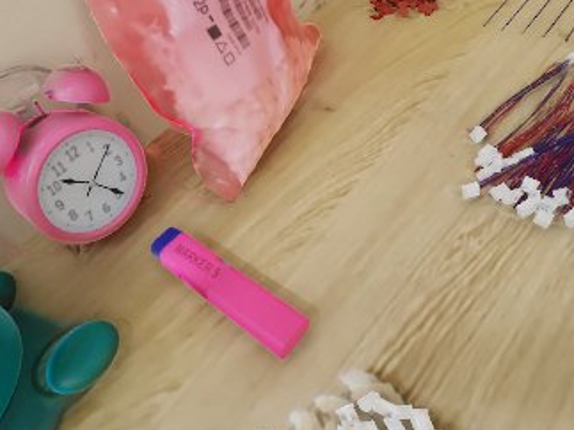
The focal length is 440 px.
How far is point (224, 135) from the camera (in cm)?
31.4
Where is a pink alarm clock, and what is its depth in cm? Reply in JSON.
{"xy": [91, 167], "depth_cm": 28.0}
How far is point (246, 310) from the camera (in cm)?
24.1
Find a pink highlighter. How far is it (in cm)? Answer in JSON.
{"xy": [269, 329], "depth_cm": 23.1}
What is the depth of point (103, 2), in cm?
27.6
